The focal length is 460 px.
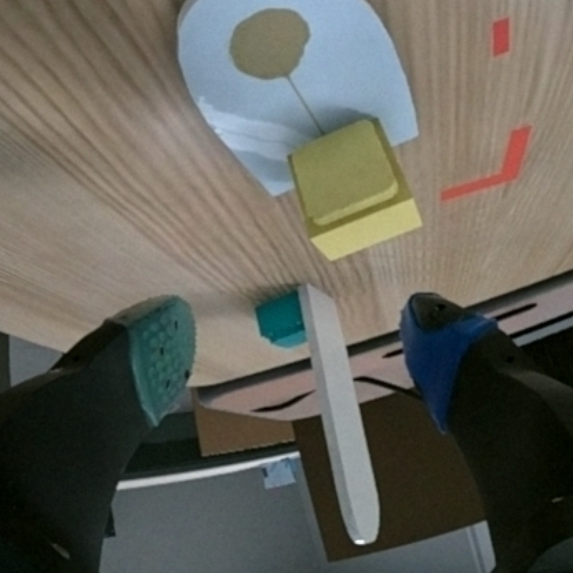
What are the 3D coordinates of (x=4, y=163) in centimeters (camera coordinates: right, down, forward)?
(-8.7, -3.7, 12.0)

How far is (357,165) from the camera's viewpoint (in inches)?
4.92

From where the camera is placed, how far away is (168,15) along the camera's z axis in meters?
0.092

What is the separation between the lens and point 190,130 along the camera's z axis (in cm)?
13.1

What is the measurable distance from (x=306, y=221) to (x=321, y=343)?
0.419ft

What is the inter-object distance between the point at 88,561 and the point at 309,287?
0.197m

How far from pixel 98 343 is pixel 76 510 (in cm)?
3.5

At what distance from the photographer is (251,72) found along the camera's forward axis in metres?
0.108

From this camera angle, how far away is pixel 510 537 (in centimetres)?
7.0

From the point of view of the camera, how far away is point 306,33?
0.099 meters

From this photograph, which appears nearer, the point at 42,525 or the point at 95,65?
the point at 42,525

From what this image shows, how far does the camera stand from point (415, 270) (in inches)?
11.18

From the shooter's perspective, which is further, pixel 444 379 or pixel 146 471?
pixel 146 471

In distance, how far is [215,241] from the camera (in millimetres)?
196

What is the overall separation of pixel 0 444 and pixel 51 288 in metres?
0.153

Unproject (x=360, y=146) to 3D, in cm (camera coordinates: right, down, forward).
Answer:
(2.1, -4.0, 12.6)

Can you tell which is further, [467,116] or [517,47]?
[467,116]

